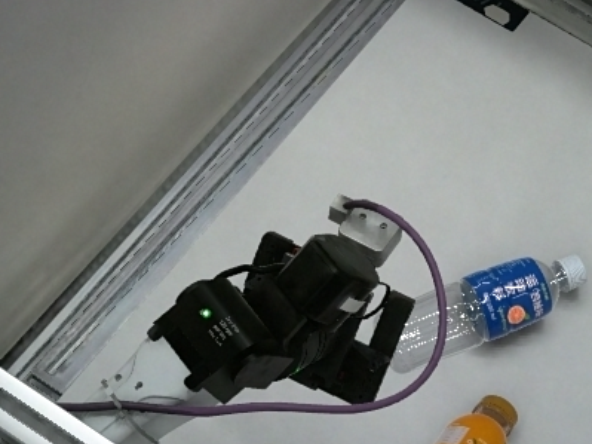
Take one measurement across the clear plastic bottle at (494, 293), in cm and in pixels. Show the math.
Physical size ≈ 6.2 cm
Edge pixels: (485, 270), (510, 330)
Size in pixels = √((510 - 485)² + (330 - 270)²) = 65 px
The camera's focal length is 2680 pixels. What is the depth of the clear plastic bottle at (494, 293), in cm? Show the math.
Depth = focal length · physical size / size in pixels = 2680 · 6.2 / 65 = 255.6 cm
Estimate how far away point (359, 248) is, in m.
2.15
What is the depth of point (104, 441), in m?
1.41
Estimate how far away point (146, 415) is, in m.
2.01
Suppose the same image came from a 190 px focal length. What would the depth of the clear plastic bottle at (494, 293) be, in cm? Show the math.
Depth = focal length · physical size / size in pixels = 190 · 6.2 / 65 = 18.1 cm
